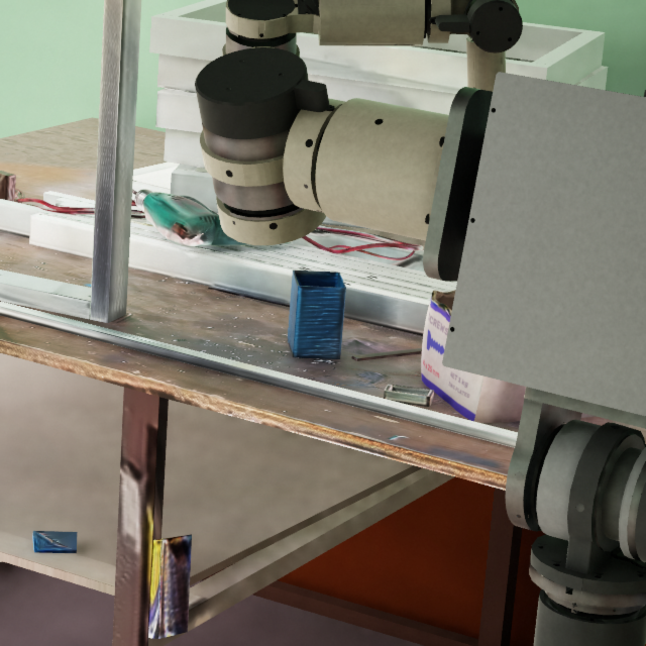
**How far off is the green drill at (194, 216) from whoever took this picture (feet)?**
approx. 9.8 feet

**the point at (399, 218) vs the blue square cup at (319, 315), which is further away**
the blue square cup at (319, 315)

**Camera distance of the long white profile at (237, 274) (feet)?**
approx. 9.7 feet

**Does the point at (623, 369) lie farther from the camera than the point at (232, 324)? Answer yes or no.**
no

